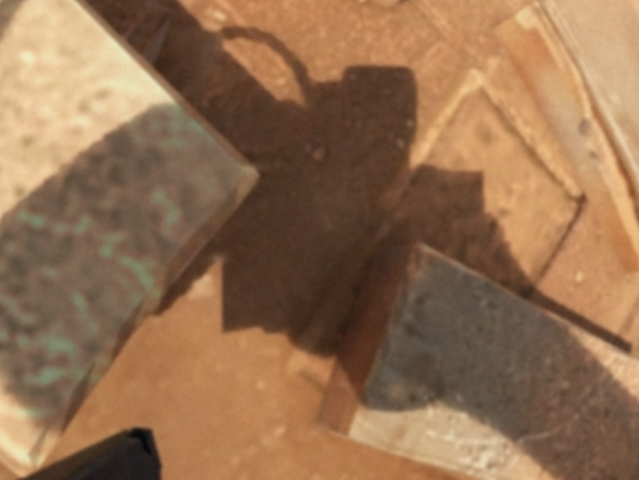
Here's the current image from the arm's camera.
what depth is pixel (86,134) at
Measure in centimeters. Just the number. 14.1
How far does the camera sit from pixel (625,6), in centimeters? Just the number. 37.0
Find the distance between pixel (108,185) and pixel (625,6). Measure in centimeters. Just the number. 37.7
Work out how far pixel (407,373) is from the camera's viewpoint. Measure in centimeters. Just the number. 27.2
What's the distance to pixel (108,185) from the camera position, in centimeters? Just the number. 14.2
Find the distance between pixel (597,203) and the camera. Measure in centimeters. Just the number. 38.7
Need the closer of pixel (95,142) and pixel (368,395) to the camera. pixel (95,142)
